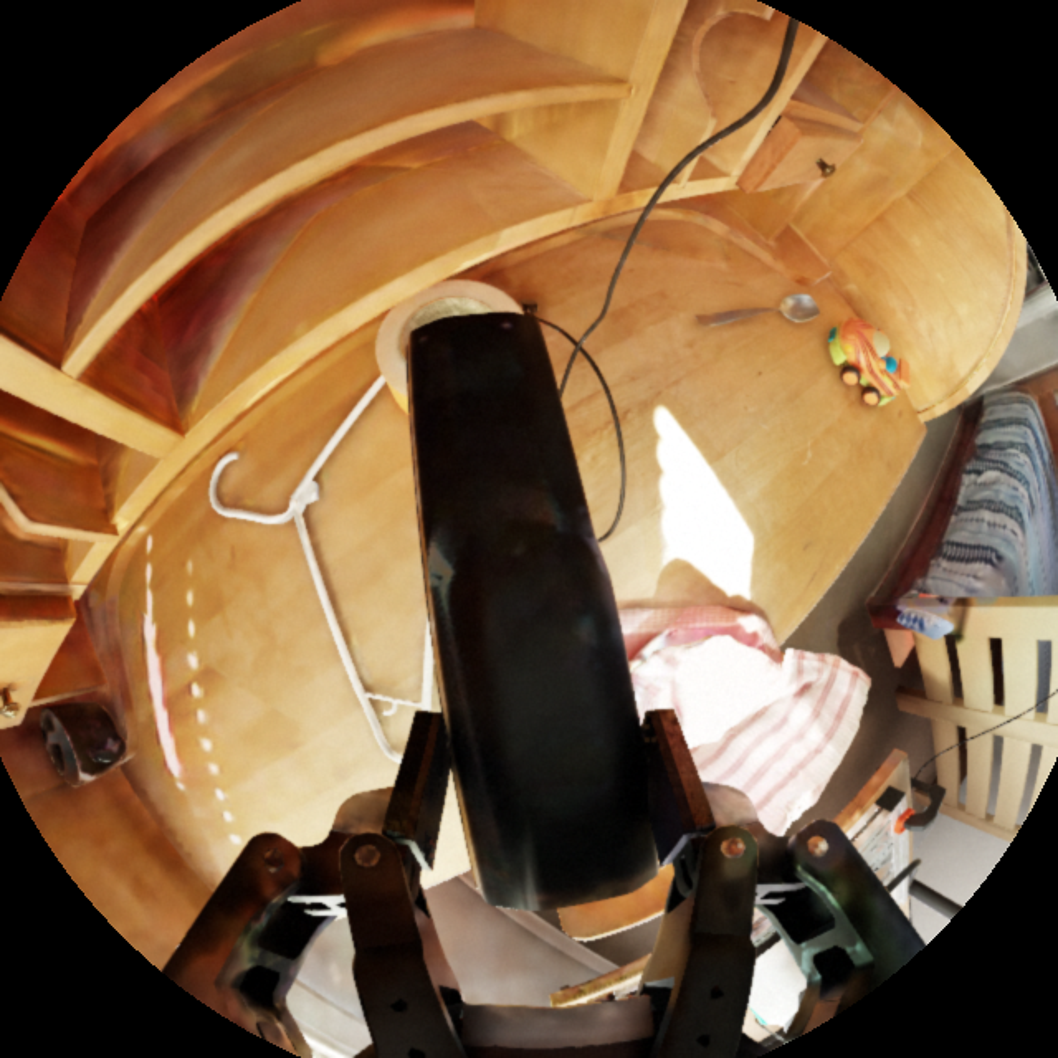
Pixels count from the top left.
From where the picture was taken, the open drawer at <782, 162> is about 16 centimetres away.
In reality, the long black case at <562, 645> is 5 centimetres wide.
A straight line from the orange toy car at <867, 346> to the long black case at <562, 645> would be 51 centimetres long.
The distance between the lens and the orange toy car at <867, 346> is 31 centimetres.
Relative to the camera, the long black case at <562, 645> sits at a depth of 9 centimetres.
